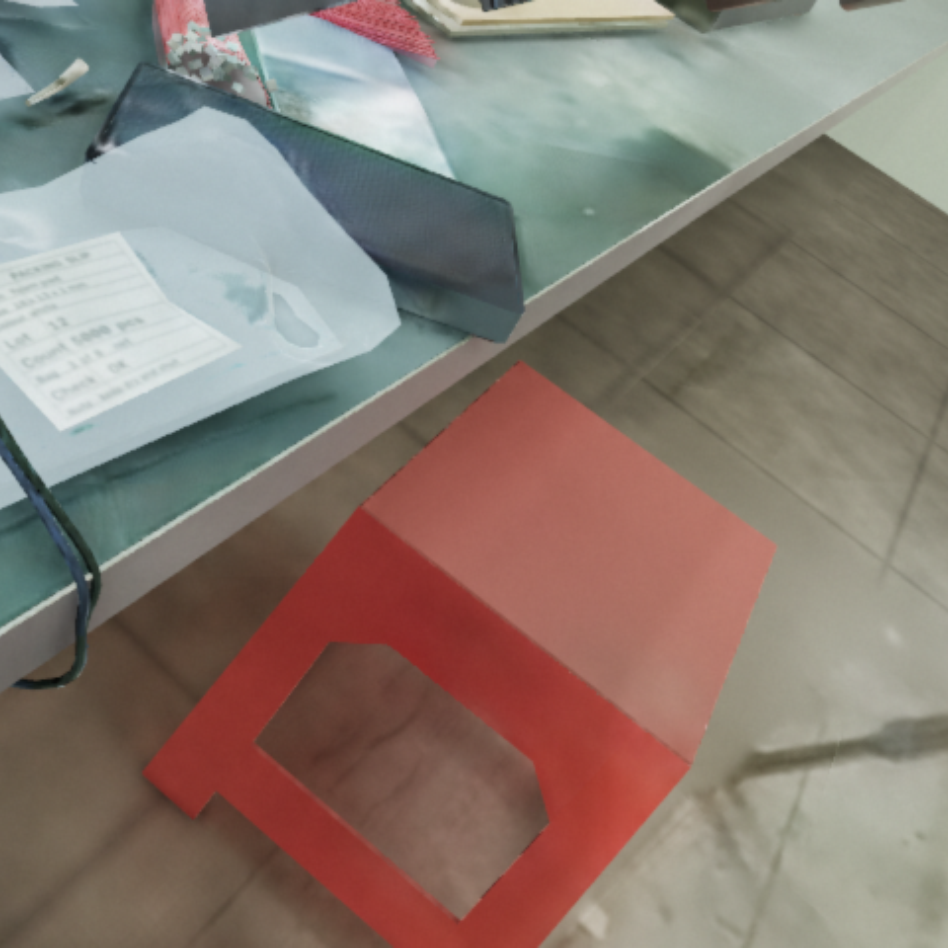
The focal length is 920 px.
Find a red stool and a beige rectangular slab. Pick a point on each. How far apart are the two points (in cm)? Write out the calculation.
Red stool: at (552, 631), depth ≈ 67.1 cm
Beige rectangular slab: at (500, 30), depth ≈ 58.1 cm
Offset across the image ≈ 39.8 cm
Depth offset = 67.1 − 58.1 = 9.0 cm
Straight-line distance = √(offset across the image² + depth offset²) = √(39.8² + 9.0²) = 40.8 cm
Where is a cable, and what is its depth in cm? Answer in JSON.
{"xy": [36, 482], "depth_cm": 20.3}
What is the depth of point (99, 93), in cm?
35.7
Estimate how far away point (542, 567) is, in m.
0.71
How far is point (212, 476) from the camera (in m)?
0.25
